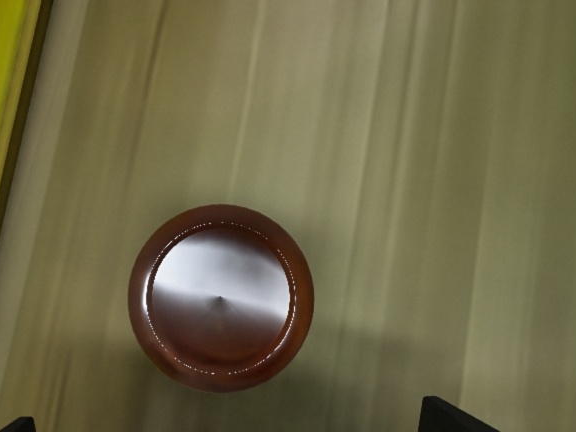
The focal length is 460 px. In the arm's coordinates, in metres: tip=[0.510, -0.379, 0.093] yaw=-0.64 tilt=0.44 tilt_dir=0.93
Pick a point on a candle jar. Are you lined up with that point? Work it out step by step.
Candle jar: at (210, 294)
Where the gripper would land: (226, 384)
Error right in the image ≈ -0.005 m
Error up in the image ≈ 0.028 m
Image right, in the arm's axes = (cos(yaw), sin(yaw)) = (cos(-0.64), sin(-0.64)) = (0.802, -0.597)
Image up, in the arm's axes = (-sin(yaw), cos(yaw)) = (0.597, 0.802)
Move = error right · image right + error up · image up = -0.005 · (0.802, -0.597) + 0.028 · (0.597, 0.802) = (0.013, 0.025) m
Goal = tip + move = (0.510, -0.379) + (0.013, 0.025) = (0.523, -0.354) m
Distance to move = √(0.013² + 0.025²) = 0.028 m
Lined up (within 0.02 m)? 0.028 ≥ 0.02, so no
